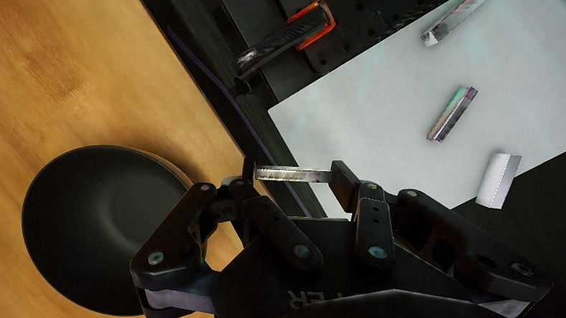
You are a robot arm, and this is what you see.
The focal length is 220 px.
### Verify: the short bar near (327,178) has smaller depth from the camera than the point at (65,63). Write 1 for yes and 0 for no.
1

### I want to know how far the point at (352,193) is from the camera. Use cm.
Roughly 13.9 cm.

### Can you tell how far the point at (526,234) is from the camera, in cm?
Roughly 122.9 cm.

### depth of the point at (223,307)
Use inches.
Roughly 2.4 in.

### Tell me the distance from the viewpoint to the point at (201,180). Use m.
Roughly 0.245 m.

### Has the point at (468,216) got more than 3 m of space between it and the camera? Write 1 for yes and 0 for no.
0

